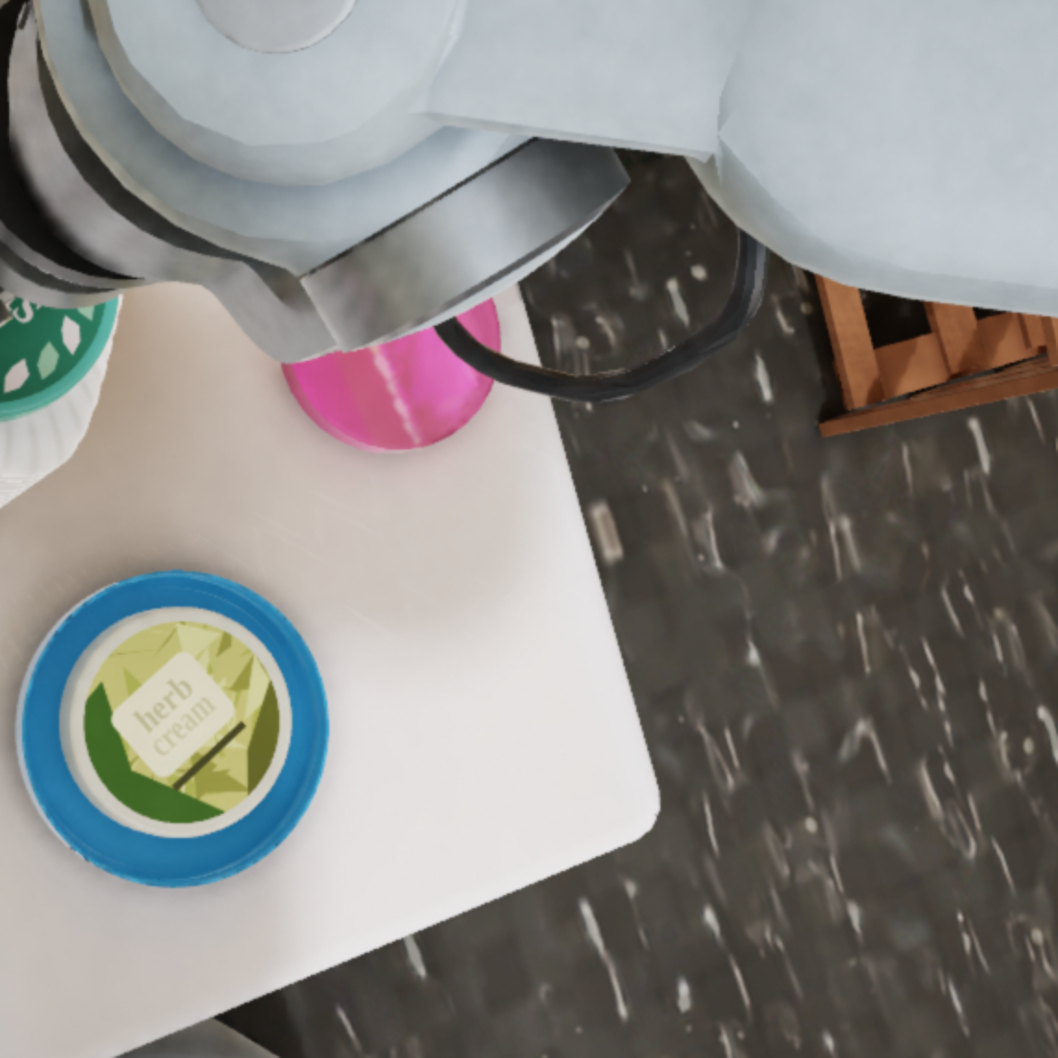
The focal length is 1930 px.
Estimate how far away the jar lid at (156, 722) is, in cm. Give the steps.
Physical size ~ 9.8 cm
Edges: (59, 722), (292, 722)
Size in the image = 292 - 59 = 233 px
Distance = focal length * physical size / size in the image = 1930 * 9.8 / 233 = 81.2 cm
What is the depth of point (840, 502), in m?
1.463
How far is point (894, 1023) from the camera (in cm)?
145.5
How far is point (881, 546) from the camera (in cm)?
147.3
